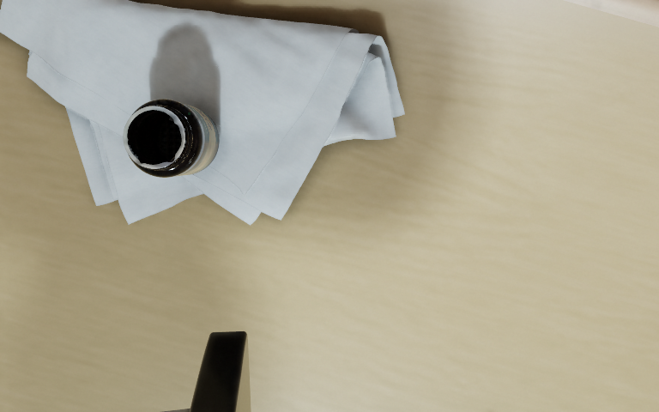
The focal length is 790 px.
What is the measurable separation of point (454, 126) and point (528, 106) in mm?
51

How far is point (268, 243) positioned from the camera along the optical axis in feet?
1.780

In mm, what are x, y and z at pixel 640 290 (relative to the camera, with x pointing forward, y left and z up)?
(538, -212, -58)

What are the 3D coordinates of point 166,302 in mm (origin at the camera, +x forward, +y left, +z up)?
(547, 113, -67)

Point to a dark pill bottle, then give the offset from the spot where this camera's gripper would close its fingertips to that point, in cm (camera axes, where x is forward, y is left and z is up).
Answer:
(165,151), offset (35.3, 13.6, 6.6)

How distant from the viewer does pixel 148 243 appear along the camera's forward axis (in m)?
0.545

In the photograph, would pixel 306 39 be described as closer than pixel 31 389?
Yes

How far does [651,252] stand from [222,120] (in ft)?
0.992

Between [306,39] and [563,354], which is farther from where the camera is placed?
[563,354]

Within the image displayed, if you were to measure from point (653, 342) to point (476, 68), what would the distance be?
0.731ft

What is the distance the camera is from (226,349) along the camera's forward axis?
0.145 m

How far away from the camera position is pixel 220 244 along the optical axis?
54.3 centimetres

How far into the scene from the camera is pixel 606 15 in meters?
0.527

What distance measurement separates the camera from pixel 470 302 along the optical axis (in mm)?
542

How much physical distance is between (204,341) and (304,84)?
189 millimetres

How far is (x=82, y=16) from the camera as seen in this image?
20.13 inches

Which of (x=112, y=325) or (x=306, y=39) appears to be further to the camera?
(x=112, y=325)

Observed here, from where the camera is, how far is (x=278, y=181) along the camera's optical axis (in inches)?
20.99
